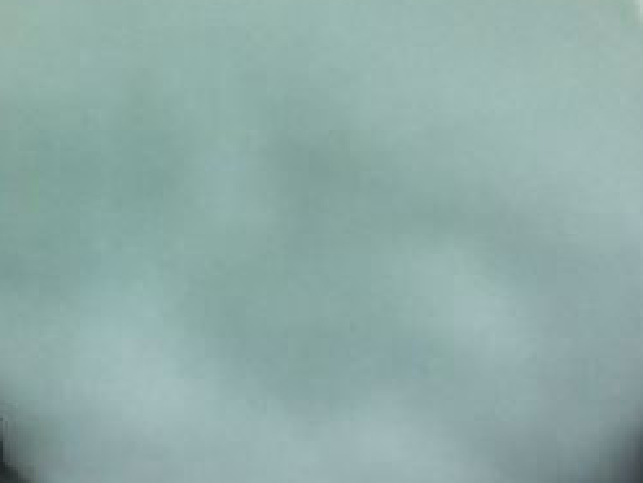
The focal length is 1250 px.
depth from camera for point (x=395, y=141)
[centimeters] Round it. Just the number.
Answer: 12
is point (x=569, y=253) closer than 6 centimeters to the camera
Yes or no?
Answer: no
What's the camera's distance to point (x=89, y=53)? [centimeters] Round it. Just the number.
Answer: 12
Is point (x=364, y=63) nearer than 5.6 centimeters to the camera or not? Yes or no?
Answer: no
what is distance of point (x=361, y=276) to the camera
[centimeters] Round it. Just the number.
Answer: 12
